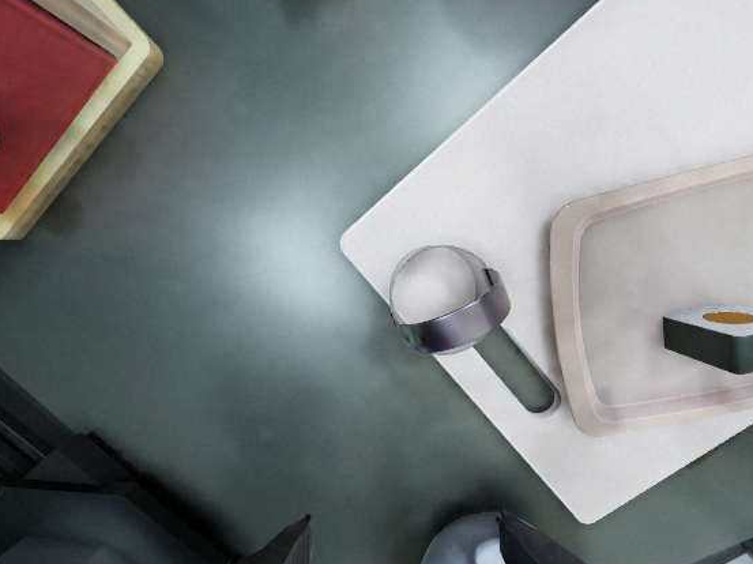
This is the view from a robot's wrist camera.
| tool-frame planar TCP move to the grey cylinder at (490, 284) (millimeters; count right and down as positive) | (47, -75) |
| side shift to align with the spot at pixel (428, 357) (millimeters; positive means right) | 23 |
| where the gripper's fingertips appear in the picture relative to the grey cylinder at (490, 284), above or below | below |
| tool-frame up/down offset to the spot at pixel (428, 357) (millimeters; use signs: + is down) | -22 |
